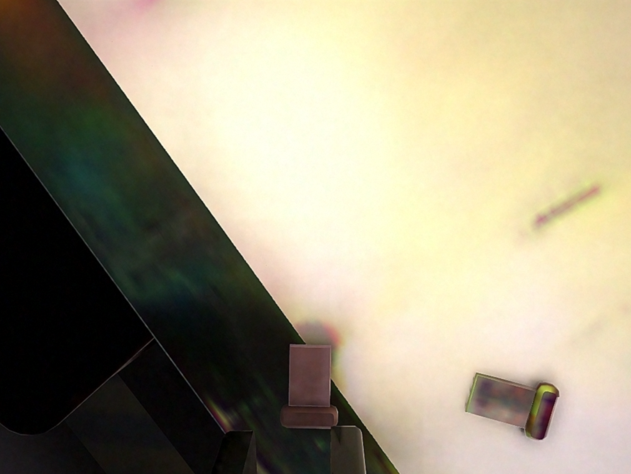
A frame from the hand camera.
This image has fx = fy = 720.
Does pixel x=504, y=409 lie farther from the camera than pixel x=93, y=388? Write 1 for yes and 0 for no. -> 0
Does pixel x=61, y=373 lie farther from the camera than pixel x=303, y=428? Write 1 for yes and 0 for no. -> 1
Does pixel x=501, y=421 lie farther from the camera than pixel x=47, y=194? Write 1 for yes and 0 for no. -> 0
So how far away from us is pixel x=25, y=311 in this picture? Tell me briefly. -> Roughly 581 mm.
